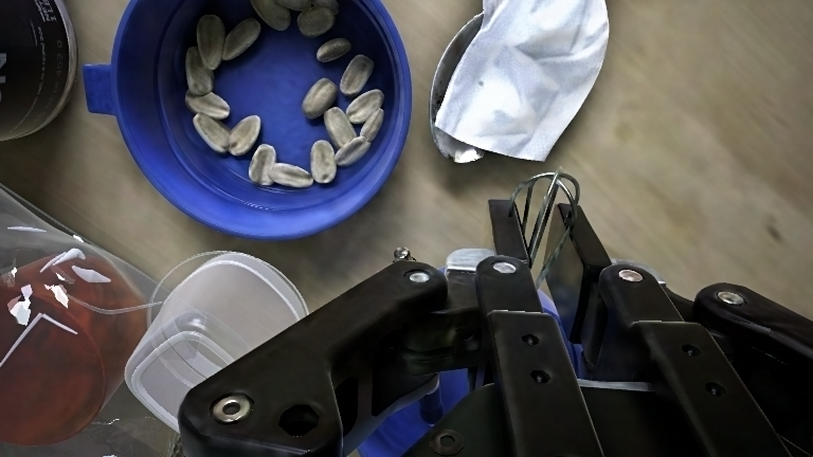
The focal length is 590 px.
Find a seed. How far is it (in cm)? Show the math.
Location: (211, 28)
Endpoints: (211, 14), (211, 69)
Size in pixels = 69 - 14 = 55 px
Actual size ≈ 2.2 cm
Depth = focal length * actual size / size in pixels = 590 * 2.2 / 55 = 23.6 cm
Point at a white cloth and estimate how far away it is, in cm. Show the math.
Location: (549, 43)
Endpoints: (469, 44), (588, 93)
Size in pixels = sqrt((588 - 469)^2 + (93 - 44)^2) = 129 px
Actual size ≈ 5.2 cm
Depth = focal length * actual size / size in pixels = 590 * 5.2 / 129 = 23.8 cm
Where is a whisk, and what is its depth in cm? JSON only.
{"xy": [558, 182], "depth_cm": 14.2}
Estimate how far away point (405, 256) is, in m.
0.20
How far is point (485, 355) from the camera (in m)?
0.10
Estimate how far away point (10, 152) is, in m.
0.27
